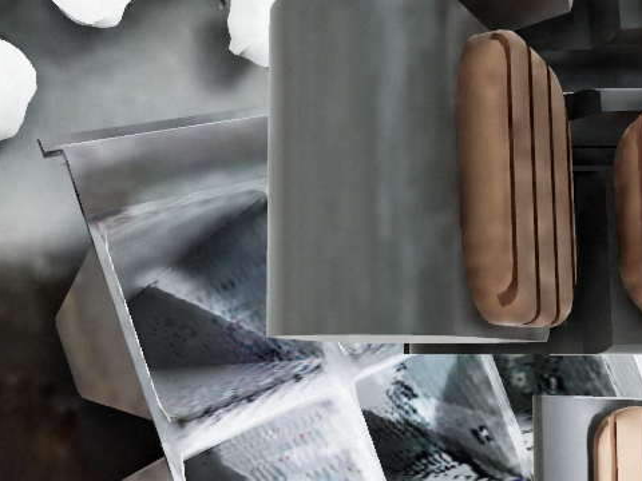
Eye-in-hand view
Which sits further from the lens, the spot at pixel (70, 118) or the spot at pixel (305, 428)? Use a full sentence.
Of the two, the spot at pixel (305, 428) and the spot at pixel (70, 118), the farther is the spot at pixel (70, 118).
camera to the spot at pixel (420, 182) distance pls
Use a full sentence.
The spot at pixel (420, 182) sits 4.4 centimeters from the camera.
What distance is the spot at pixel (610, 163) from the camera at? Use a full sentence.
From where the picture was taken, the spot at pixel (610, 163) is about 7.1 centimeters away.
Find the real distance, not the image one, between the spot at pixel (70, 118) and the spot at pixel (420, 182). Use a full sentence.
The direct distance between the spot at pixel (70, 118) and the spot at pixel (420, 182) works out to 10.7 centimeters.
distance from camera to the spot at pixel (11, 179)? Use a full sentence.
Looking through the camera, the spot at pixel (11, 179) is about 13.0 centimeters away.
